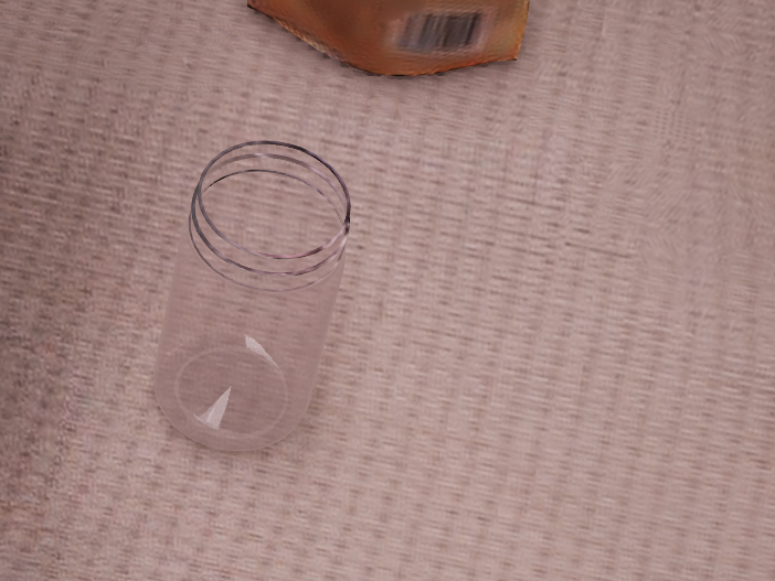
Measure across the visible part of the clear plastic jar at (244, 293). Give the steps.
Actual size ≈ 5.6 cm
Endpoints: (171, 279), (333, 311)
Size in the image = √((333 − 171)² + (311 − 279)²) = 165 px
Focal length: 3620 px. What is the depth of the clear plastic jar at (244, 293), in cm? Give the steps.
Distance from the camera = focal length × actual size ÷ size in the image = 3620 × 5.6 ÷ 165 = 122.9 cm
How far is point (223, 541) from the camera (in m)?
1.24
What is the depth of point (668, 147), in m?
1.39
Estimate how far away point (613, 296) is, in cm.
133.6
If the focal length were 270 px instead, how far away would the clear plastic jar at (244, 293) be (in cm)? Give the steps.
Distance from the camera = focal length × actual size ÷ size in the image = 270 × 5.6 ÷ 165 = 9.2 cm
